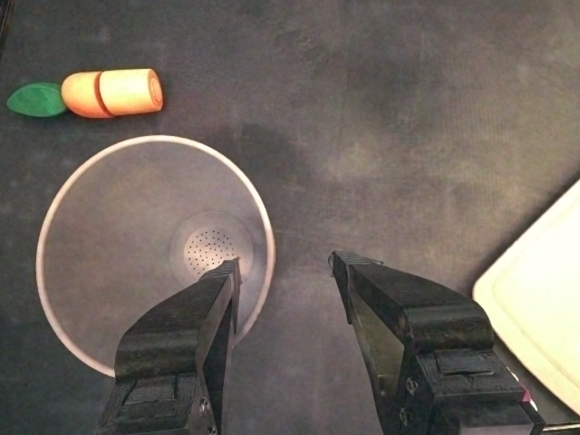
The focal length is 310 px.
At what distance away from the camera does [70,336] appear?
0.489ft

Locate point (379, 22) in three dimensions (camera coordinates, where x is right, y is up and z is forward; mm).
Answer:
(80, 177, 281)

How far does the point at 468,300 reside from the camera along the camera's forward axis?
3.21 inches

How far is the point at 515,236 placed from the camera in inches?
9.99

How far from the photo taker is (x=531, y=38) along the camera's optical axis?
27.4 centimetres

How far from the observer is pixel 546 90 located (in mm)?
268

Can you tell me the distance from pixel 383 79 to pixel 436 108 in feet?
0.169

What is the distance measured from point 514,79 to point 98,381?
1.430 ft

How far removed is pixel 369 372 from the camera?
0.370ft

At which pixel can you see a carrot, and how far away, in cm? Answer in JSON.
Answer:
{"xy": [93, 88], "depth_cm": 24.2}

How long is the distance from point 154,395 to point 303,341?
19.5cm

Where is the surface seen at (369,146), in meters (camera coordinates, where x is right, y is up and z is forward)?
(0.068, 0.061, 0.267)

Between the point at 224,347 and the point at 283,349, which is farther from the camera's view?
the point at 283,349

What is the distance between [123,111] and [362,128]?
0.683 feet

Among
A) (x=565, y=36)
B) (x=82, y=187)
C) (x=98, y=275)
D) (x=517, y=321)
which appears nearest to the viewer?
(x=82, y=187)

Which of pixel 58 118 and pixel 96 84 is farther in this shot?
pixel 58 118

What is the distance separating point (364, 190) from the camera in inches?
10.32

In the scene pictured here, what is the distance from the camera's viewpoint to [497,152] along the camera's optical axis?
10.34 inches
